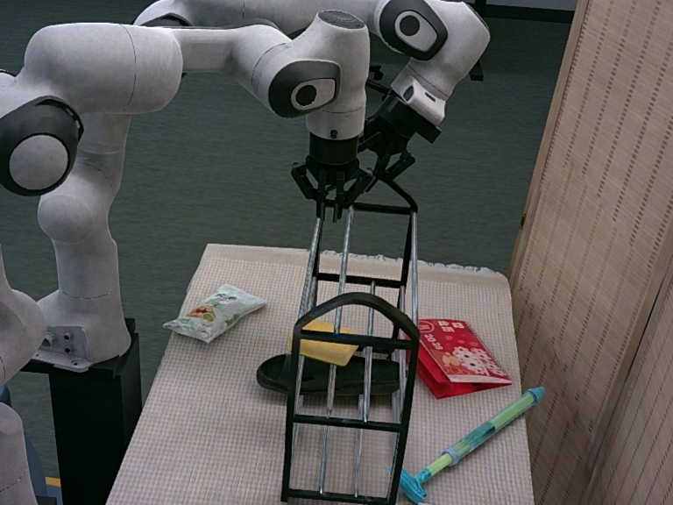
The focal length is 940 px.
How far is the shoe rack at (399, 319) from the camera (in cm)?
137.3
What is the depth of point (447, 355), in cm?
185.4
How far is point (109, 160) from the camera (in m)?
1.661
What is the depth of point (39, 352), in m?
1.796
